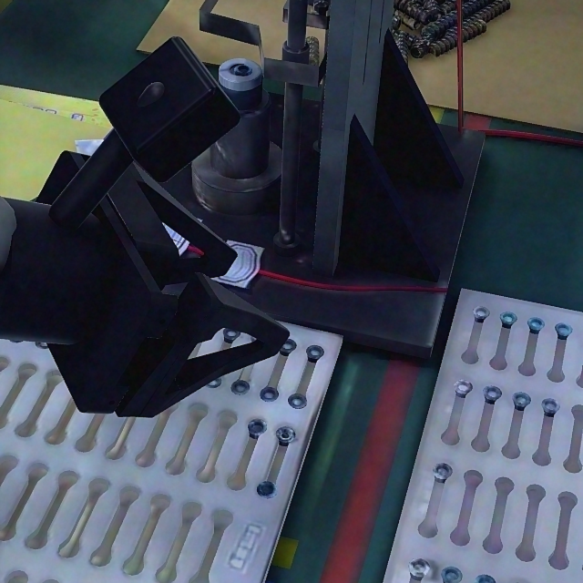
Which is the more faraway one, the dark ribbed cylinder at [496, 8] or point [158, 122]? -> dark ribbed cylinder at [496, 8]
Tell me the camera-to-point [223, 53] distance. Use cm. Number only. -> 87.5
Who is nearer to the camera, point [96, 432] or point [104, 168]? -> point [104, 168]
